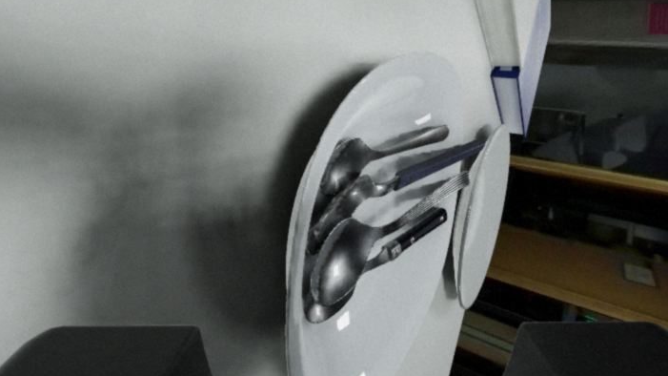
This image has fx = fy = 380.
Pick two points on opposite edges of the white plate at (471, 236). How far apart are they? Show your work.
True span ≈ 22.9 cm
Edge pixels: (460, 306), (496, 127)
Span in the image = √((496 - 460)² + (306 - 127)²) = 183 px
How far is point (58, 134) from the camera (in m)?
0.101
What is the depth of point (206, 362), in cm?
5.0
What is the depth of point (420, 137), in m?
0.262
